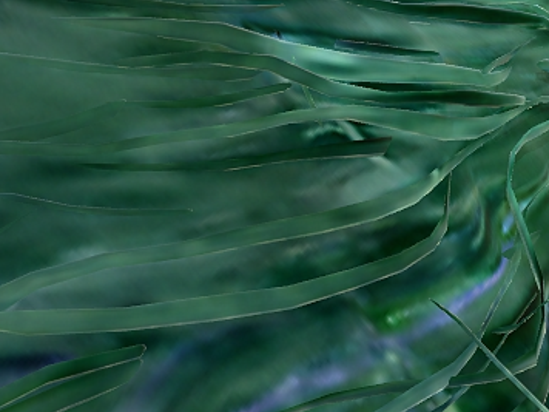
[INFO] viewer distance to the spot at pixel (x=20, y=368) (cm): 17.9
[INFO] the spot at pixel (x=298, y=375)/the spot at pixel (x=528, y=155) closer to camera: spot at pixel (x=298, y=375)
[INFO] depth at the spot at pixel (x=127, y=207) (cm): 21.7
